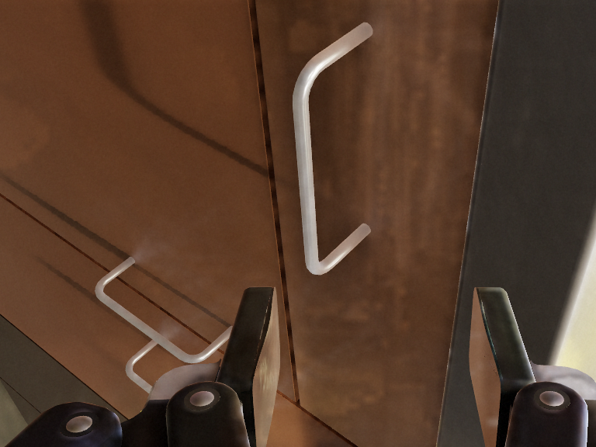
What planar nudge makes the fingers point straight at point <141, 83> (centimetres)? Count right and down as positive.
(-11.2, 0.0)
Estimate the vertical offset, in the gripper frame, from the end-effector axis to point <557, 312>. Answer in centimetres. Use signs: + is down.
3.2
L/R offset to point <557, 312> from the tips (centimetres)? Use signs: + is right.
5.8
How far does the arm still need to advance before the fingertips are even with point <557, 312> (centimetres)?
5.6
